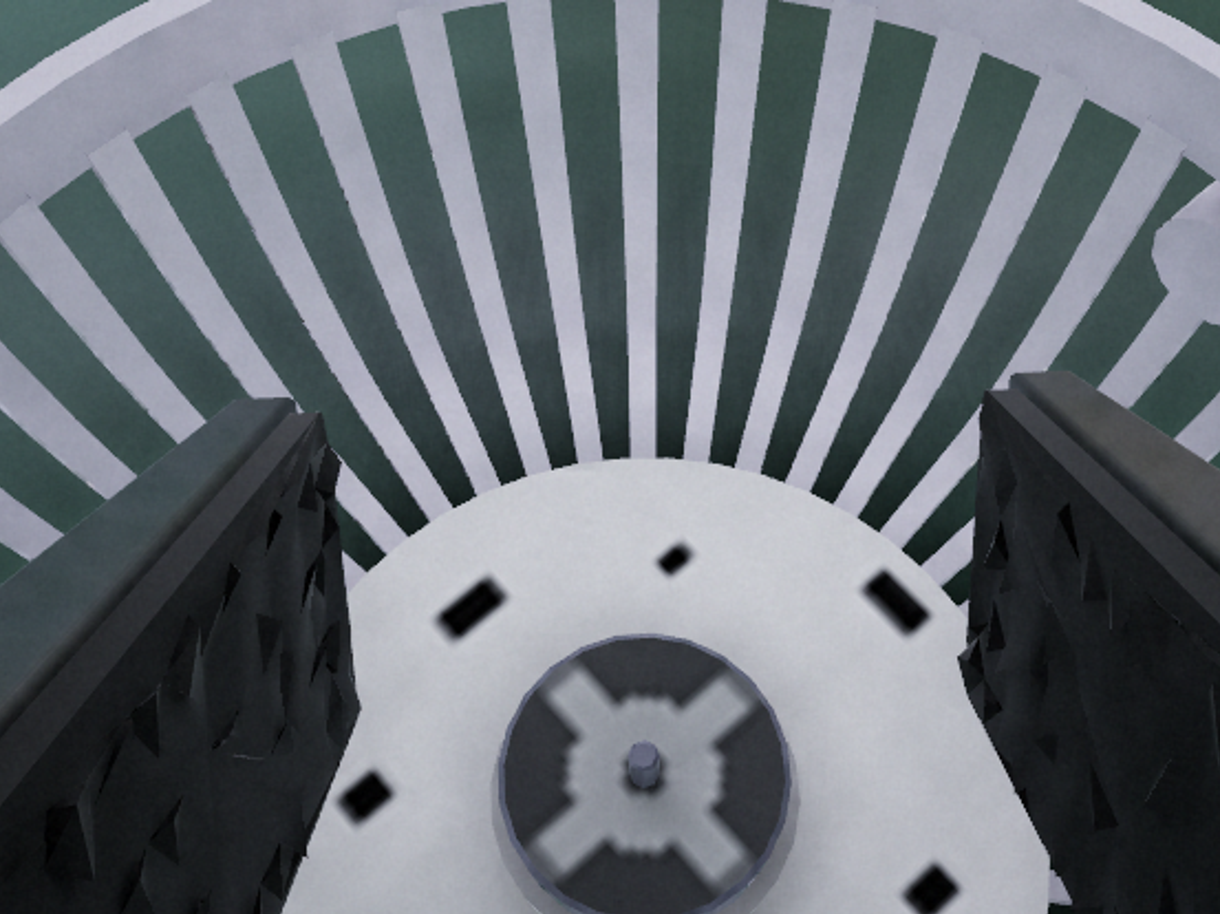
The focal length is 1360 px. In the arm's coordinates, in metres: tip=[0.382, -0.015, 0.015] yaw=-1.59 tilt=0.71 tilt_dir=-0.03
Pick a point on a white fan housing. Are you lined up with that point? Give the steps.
White fan housing: at (546, 714)
Going straight down, the gripper lands at: (657, 672)
Offset right in the picture ≈ -0.010 m
Offset up in the picture ≈ -0.004 m
Picture right, in the arm's axes = (cos(yaw), sin(yaw)) = (cos(-1.59), sin(-1.59)) = (-0.019, -1.000)
Picture up, in the arm's axes = (-sin(yaw), cos(yaw)) = (1.000, -0.019)
Move = offset right * picture right + offset up * picture up = -0.010 * (-0.019, -1.000) + (-0.004) * (1.000, -0.019) = (-0.004, 0.010) m
Target = tip + move = (0.382, -0.015) + (-0.004, 0.010) = (0.378, -0.005) m
Length of the move = sqrt((-0.004)^2 + 0.010^2) = 0.011 m
Lined up (within 0.02 m)? 0.011 < 0.02, so yes
